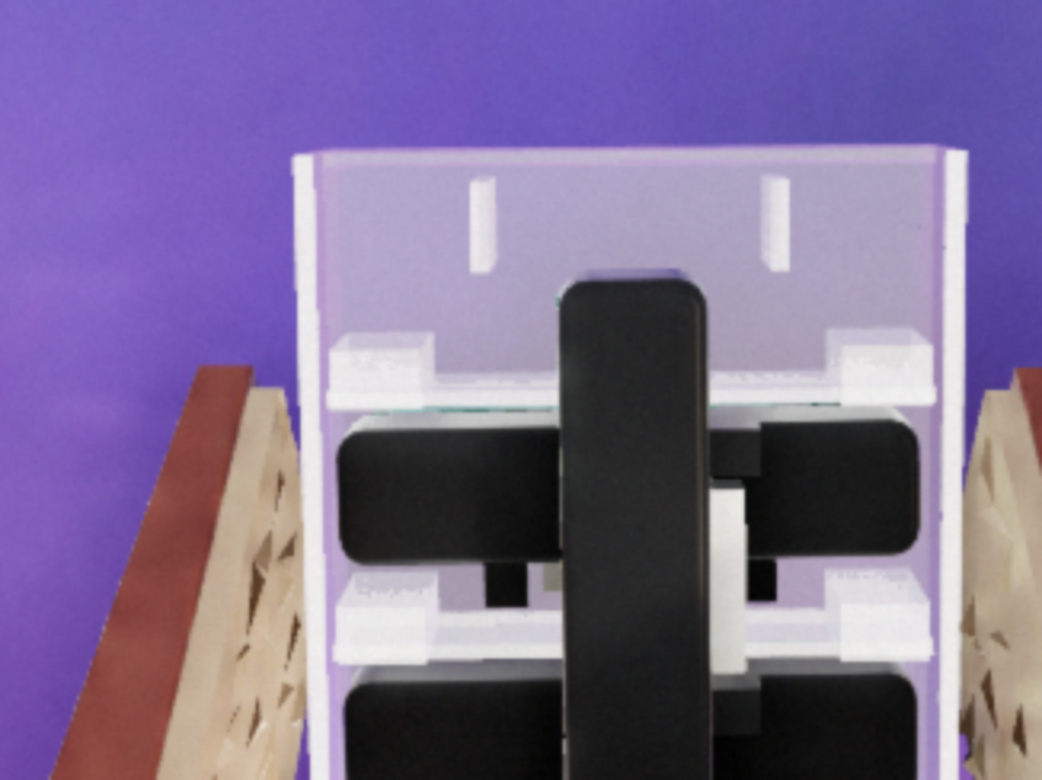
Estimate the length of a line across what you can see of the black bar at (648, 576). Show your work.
Actual span ≈ 1.2 cm
Opposite edges: (563, 578), (744, 575)
Apparent span = √((744 - 563)² + (578 - 575)²) = 181 px
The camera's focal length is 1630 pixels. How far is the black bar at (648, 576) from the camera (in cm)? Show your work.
Depth = focal length · actual span / apparent span = 1630 · 1.2 / 181 = 10.8 cm
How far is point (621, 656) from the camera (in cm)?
10.3
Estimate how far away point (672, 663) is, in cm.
10.3
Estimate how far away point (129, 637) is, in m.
0.09
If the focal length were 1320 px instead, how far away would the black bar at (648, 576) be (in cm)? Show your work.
Depth = focal length · actual span / apparent span = 1320 · 1.2 / 181 = 8.8 cm
